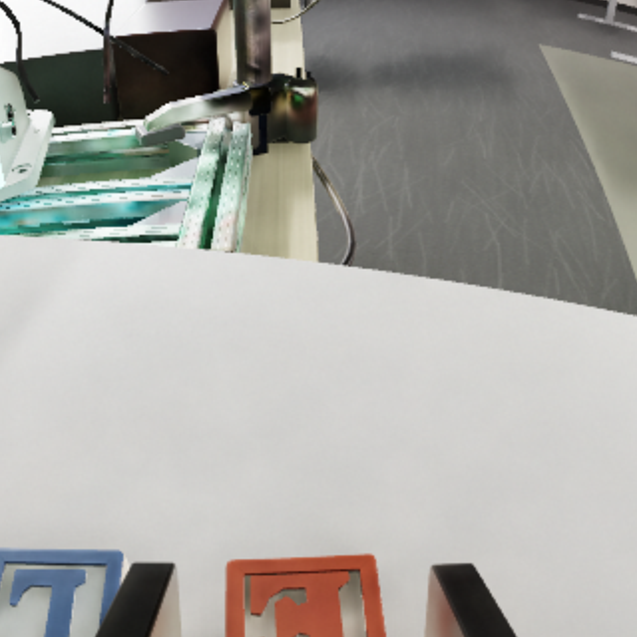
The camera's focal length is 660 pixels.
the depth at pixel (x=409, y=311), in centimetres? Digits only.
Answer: 23.6
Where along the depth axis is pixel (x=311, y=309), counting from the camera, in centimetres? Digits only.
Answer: 23.4
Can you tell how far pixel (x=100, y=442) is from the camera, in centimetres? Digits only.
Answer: 18.3
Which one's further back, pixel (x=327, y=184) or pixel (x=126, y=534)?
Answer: pixel (x=327, y=184)
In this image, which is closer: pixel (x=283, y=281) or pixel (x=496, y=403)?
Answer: pixel (x=496, y=403)
